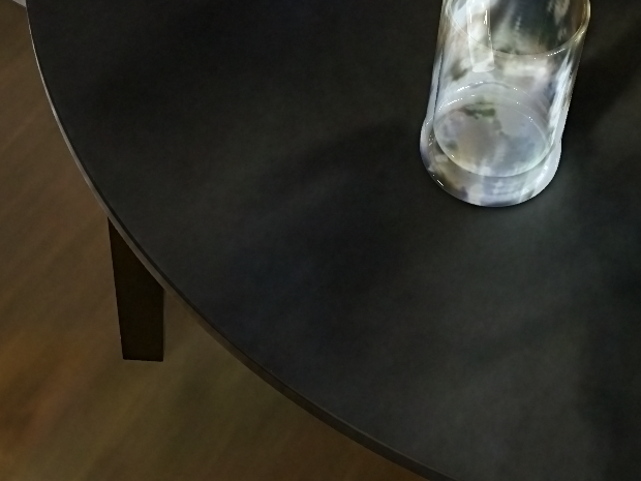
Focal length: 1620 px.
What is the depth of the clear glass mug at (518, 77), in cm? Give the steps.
Physical size: about 8.9 cm
Edge pixels: (434, 60), (572, 89)
Size in pixels = sqrt((572 - 434)^2 + (89 - 60)^2) = 141 px
Depth = focal length * physical size / size in pixels = 1620 * 8.9 / 141 = 102.3 cm
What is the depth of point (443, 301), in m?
1.05
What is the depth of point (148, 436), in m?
1.81
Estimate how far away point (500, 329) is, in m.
1.04
